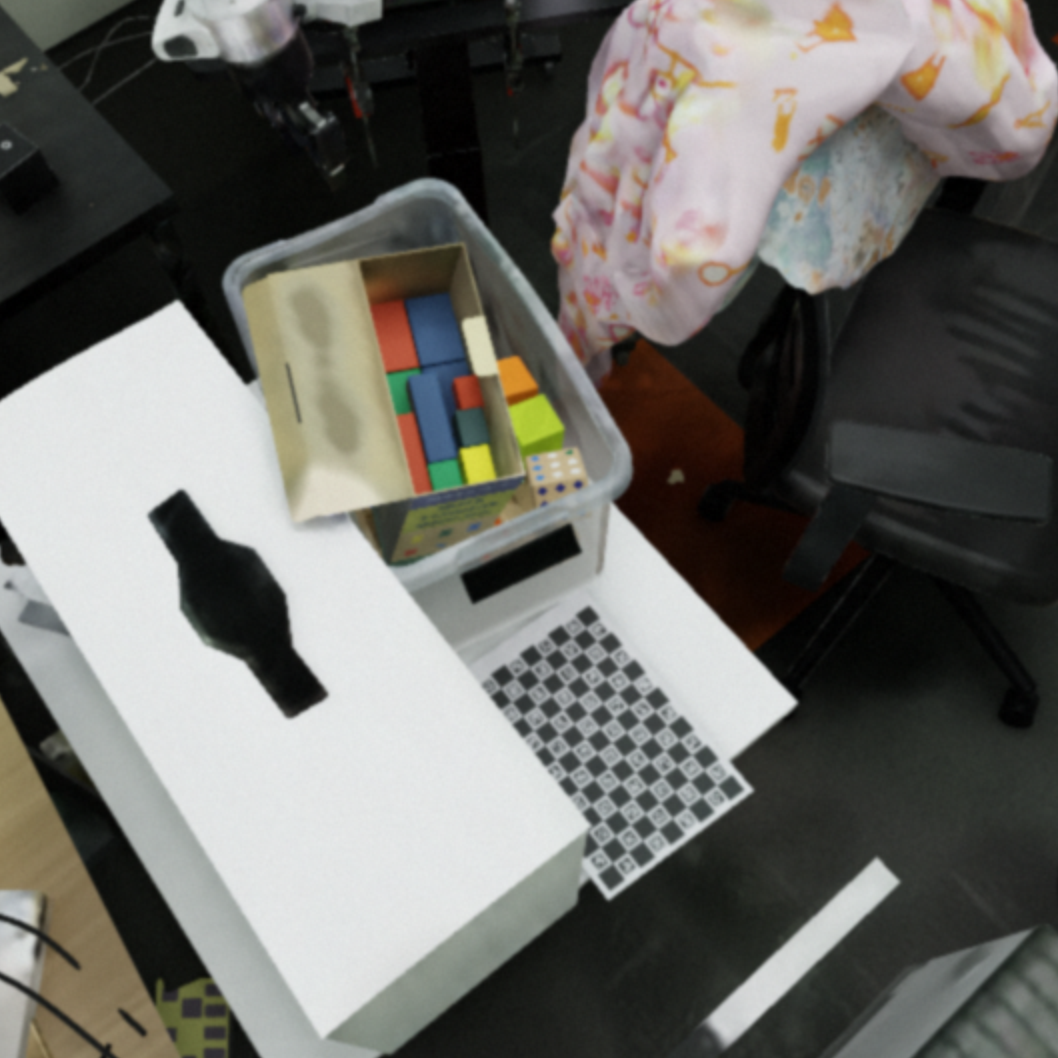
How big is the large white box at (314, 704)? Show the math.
True span ≈ 65.3 cm
Edges: (92, 346), (484, 977)
Apparent span = √((484 - 92)² + (977 - 346)²) = 743 px
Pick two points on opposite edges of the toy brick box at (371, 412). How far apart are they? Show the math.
True span ≈ 20.2 cm
Edges: (272, 434), (501, 384)
Apparent span = √((501 - 272)² + (434 - 384)²) = 234 px
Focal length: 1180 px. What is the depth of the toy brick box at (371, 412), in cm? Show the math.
Depth = focal length · true span / apparent span = 1180 · 20.2 / 234 = 101.9 cm
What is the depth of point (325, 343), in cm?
99.4
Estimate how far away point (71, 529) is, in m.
0.979
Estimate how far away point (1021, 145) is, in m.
1.205
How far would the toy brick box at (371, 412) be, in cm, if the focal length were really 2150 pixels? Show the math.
Depth = focal length · true span / apparent span = 2150 · 20.2 / 234 = 185.6 cm
